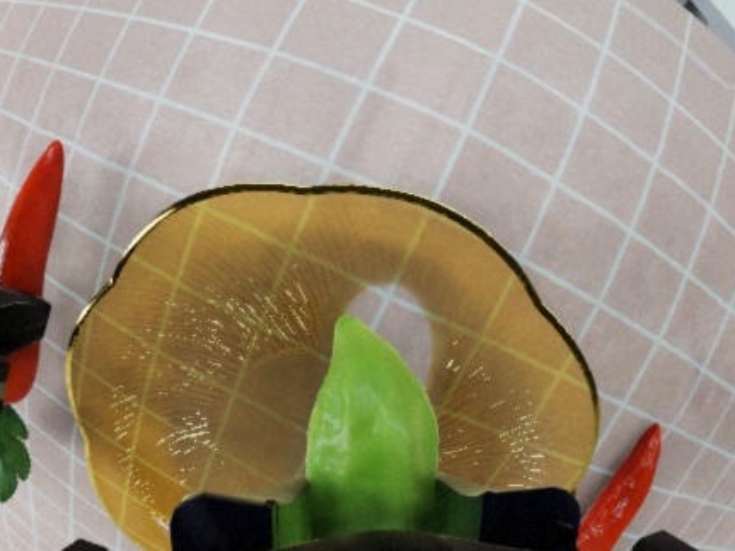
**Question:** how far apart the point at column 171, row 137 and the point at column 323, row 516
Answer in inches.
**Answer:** 7 in

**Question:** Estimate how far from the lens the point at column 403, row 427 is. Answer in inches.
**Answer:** 4 in

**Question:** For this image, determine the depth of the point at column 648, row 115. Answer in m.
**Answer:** 0.16 m

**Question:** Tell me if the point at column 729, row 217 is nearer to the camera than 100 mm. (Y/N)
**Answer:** N

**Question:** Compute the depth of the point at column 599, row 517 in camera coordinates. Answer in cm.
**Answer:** 17 cm

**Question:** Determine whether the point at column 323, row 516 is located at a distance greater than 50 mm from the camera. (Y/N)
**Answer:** Y

